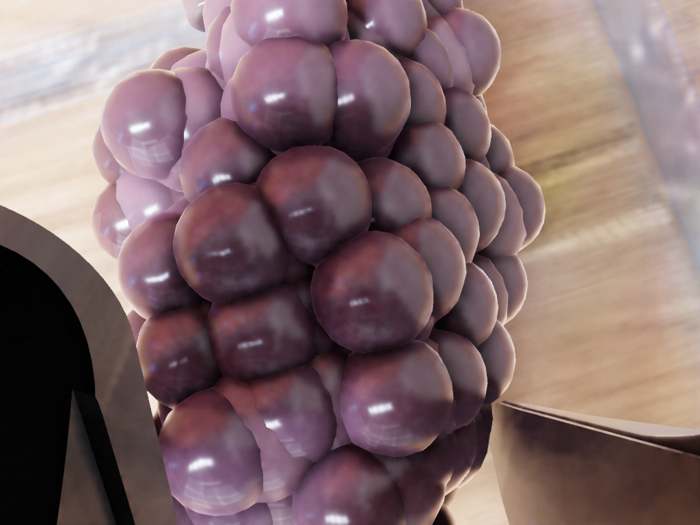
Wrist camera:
**Question:** What depth would a depth sensor at the camera report for the surface at (377, 422)?
1) 100mm
2) 285mm
3) 169mm
**Answer:** 1

**Question:** What distance is the surface at (229, 17) from the camera at?
1) 68mm
2) 114mm
**Answer:** 2

**Question:** What's the depth to the surface at (660, 22)?
1) 673mm
2) 196mm
3) 364mm
**Answer:** 2

**Question:** Let me know the depth of the surface at (356, 106).
1) 11mm
2) 50mm
3) 106mm
4) 24mm
**Answer:** 3

